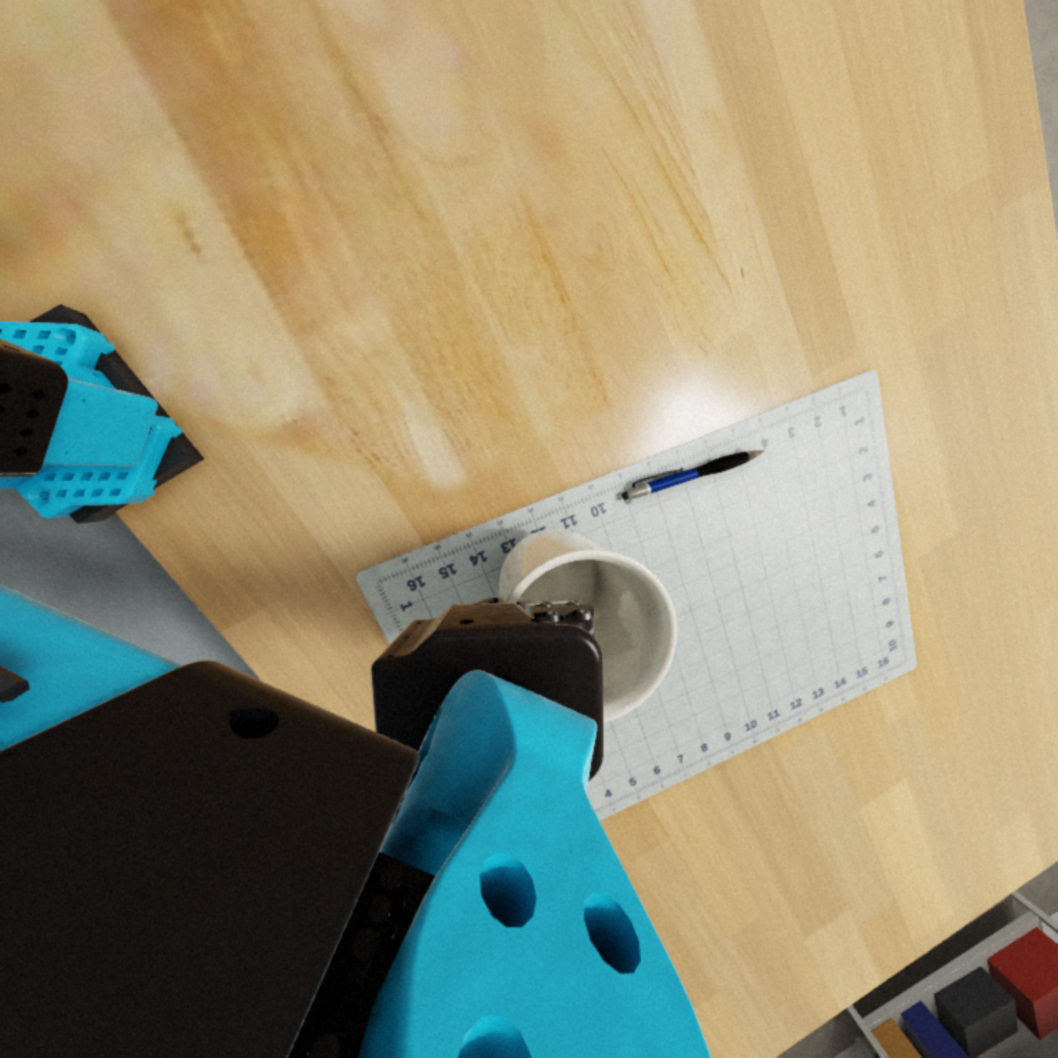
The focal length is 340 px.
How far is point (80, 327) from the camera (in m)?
0.188
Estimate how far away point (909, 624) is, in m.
0.336
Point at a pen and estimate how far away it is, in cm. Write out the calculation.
Location: (650, 488)
Edges: (621, 494), (763, 450)
Apparent size = sqrt((763 - 621)^2 + (494 - 450)^2) = 149 px
True size ≈ 12.2 cm
Depth = focal length * true size / apparent size = 340 * 12.2 / 149 = 27.8 cm
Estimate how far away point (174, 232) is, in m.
0.203
